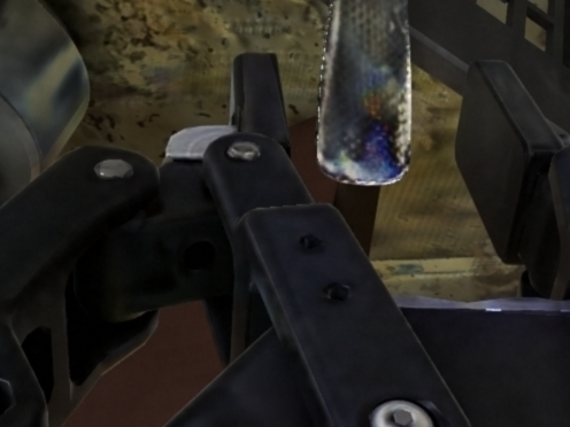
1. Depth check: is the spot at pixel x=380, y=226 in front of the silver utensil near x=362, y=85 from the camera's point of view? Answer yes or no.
no
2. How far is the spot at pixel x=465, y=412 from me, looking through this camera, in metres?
0.086 metres.
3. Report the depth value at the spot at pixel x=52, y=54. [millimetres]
I'd estimate 346 millimetres.
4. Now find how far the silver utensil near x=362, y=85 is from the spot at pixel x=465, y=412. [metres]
approx 0.092 metres
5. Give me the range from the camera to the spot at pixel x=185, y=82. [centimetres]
I'd estimate 39.9 centimetres.
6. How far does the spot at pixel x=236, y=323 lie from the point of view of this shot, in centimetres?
The spot at pixel x=236, y=323 sits about 11.2 centimetres away.
